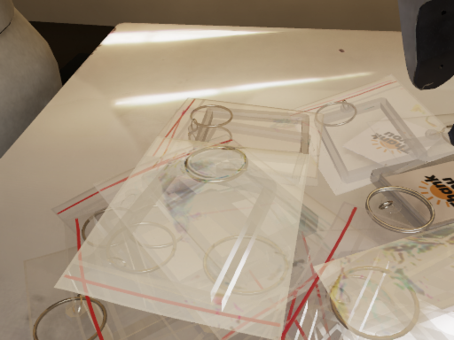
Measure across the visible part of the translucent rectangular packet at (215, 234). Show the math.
True span ≈ 6.7 cm
Opposite edges: (101, 217), (295, 247)
Span in pixels = √((295 - 101)² + (247 - 217)²) = 196 px
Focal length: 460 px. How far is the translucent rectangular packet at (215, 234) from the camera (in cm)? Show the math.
Depth = focal length · true span / span in pixels = 460 · 6.7 / 196 = 15.7 cm
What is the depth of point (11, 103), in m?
0.406
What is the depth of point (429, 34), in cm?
17.0
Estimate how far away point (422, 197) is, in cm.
20.3
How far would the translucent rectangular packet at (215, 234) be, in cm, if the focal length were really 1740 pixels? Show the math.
Depth = focal length · true span / span in pixels = 1740 · 6.7 / 196 = 59.5 cm
